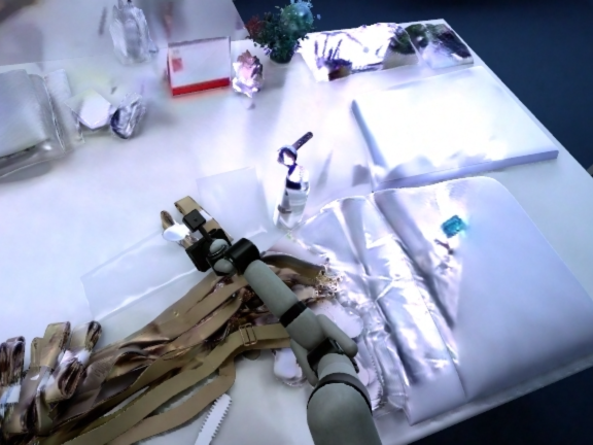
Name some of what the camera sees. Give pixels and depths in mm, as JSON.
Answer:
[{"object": "white plastic bags", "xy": [480, 286], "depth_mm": 1075}, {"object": "flat serrated strip", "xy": [216, 412], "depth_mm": 912}]

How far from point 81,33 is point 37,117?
544mm

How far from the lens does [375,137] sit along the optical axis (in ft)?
4.681

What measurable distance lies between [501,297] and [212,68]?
1145 mm

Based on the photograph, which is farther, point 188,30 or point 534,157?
point 188,30

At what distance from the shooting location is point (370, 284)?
108.3 cm

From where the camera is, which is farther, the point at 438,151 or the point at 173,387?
the point at 438,151

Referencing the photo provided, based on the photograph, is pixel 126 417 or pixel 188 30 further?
pixel 188 30

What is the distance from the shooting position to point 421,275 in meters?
1.099

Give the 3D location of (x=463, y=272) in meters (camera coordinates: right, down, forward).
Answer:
(0.422, 0.127, 1.091)

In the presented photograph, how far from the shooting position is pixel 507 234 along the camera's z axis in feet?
3.871

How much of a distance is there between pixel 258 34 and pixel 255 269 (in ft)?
3.164

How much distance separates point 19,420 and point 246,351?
475mm

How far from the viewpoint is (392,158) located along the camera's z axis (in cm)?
137.9

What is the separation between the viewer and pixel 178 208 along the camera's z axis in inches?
45.91

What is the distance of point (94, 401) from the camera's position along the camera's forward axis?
853mm

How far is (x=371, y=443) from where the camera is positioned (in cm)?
52.3

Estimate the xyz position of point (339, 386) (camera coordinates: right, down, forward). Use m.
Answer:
(0.055, 0.215, 0.553)
